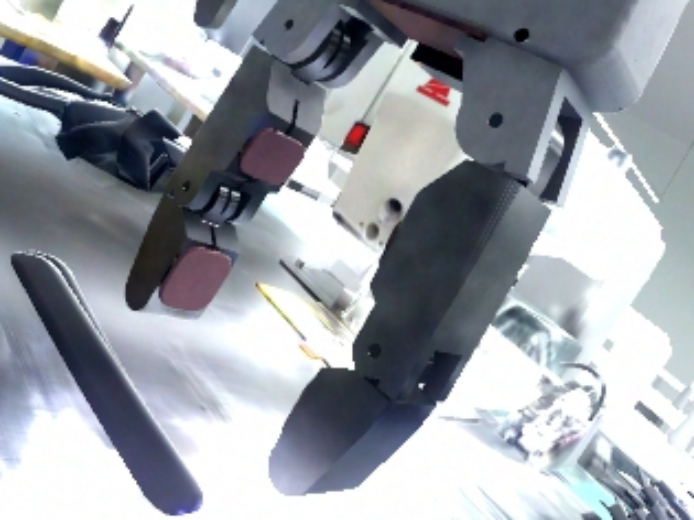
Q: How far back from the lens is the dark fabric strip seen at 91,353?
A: roughly 30.8 centimetres
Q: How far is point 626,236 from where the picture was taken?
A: roughly 78.2 centimetres
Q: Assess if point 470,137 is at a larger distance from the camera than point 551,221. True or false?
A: false
